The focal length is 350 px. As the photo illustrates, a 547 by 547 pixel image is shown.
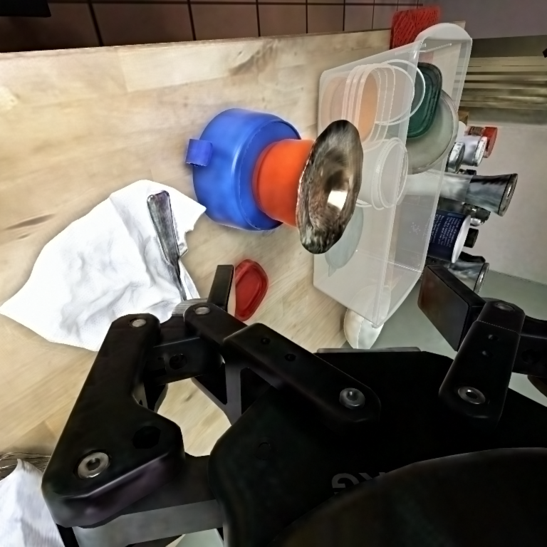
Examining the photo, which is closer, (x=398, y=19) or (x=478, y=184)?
(x=398, y=19)

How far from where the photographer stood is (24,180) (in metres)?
0.21

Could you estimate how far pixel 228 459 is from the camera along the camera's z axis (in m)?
0.07

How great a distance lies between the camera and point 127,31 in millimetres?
1067

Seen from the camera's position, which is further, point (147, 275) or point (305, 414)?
point (147, 275)

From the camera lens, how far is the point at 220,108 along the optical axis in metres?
0.30

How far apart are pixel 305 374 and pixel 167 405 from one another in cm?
32.7

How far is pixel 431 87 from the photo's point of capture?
0.46 metres

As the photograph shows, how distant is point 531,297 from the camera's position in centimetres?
84.0

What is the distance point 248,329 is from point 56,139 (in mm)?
195

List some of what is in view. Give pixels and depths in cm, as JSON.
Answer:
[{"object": "round lid", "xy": [448, 129], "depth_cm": 47.1}, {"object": "small metal dish", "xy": [315, 213], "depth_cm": 30.2}, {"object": "white napkin", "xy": [82, 310], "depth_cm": 24.4}, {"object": "clear plastic container", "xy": [393, 246], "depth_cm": 59.2}, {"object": "metal spoon", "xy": [166, 238], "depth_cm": 29.0}, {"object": "blue bowl", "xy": [227, 154], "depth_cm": 27.8}]

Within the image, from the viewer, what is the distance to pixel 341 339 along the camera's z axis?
72.0 centimetres

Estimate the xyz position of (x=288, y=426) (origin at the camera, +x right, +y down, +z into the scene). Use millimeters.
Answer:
(3, 33, 75)

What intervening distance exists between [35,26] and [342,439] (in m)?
1.22

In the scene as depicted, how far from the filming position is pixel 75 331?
242 mm

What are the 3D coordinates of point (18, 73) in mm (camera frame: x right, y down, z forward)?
(-136, -107, 189)

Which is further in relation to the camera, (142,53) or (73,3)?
(73,3)

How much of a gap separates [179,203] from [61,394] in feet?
0.56
